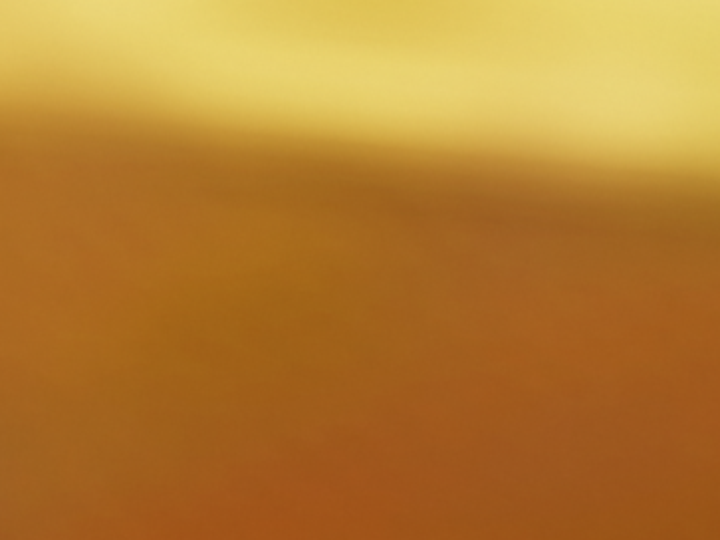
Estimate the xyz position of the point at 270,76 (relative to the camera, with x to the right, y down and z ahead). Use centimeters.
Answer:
(-0.9, -1.9, 36.7)

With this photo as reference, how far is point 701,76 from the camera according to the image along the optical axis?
14.43 inches

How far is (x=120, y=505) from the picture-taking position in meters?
0.40

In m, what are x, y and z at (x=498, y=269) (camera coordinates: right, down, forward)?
(0.014, 0.000, 0.379)

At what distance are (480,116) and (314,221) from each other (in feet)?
0.07

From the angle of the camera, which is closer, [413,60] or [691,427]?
[413,60]

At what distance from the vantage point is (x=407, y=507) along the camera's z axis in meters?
0.40

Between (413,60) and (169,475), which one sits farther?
(169,475)

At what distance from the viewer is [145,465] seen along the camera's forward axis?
0.39 m

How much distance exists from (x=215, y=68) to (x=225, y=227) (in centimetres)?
1.9

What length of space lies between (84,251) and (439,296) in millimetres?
37

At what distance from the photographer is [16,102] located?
0.37 m

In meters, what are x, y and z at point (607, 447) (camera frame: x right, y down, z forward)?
(0.026, 0.019, 0.391)

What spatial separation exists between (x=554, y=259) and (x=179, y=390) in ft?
0.14

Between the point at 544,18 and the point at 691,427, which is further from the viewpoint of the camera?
the point at 691,427

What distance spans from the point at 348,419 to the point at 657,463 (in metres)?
0.03

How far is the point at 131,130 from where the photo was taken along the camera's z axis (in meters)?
0.37

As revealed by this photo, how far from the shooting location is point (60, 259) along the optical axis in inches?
14.92

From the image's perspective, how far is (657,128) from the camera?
0.37 meters

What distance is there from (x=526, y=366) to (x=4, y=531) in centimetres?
6.0

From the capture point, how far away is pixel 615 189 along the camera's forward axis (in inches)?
14.71
